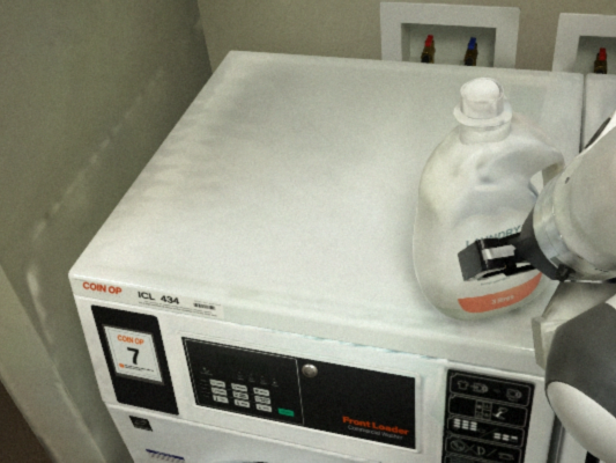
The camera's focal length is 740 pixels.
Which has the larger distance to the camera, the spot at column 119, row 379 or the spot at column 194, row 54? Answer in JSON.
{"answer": "spot at column 194, row 54"}
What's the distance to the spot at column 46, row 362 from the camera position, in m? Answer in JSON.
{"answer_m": 1.24}
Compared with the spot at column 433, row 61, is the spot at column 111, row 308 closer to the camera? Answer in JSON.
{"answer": true}
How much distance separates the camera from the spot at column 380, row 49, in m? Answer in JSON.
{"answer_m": 1.56}
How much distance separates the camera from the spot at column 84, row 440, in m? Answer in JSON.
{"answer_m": 1.41}
